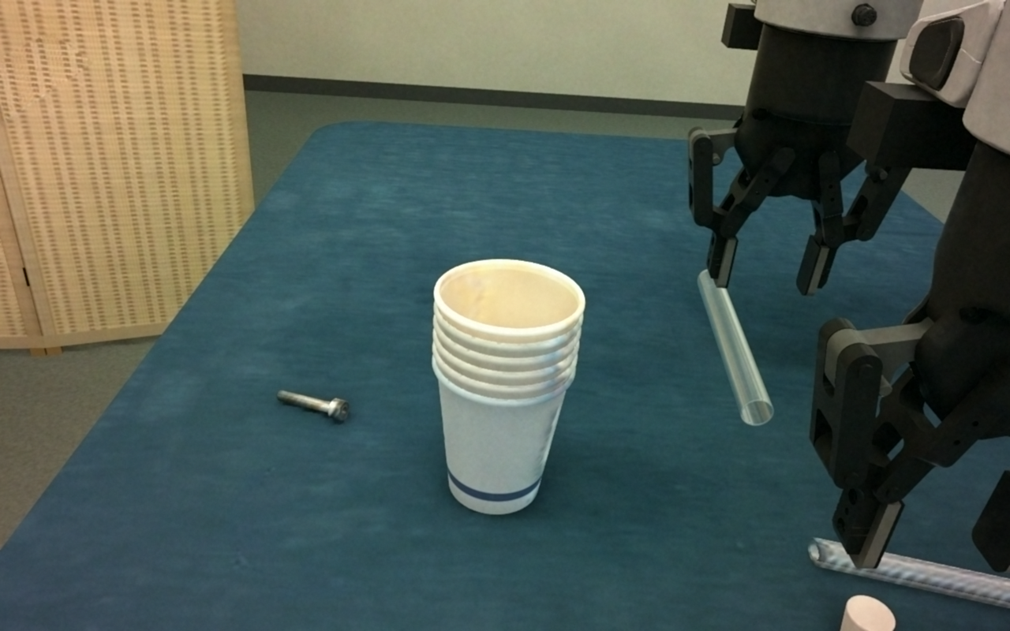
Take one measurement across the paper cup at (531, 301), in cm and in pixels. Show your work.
True size ~ 7.3 cm
Edge pixels: (435, 301), (584, 301)
Size in the image = 584 - 435 = 149 px
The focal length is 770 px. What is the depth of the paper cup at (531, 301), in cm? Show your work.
Distance = focal length * true size / size in the image = 770 * 7.3 / 149 = 37.7 cm
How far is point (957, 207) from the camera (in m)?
0.25
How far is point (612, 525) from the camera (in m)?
0.42
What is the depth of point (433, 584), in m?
0.38
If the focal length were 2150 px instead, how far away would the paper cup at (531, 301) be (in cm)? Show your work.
Distance = focal length * true size / size in the image = 2150 * 7.3 / 149 = 105.3 cm
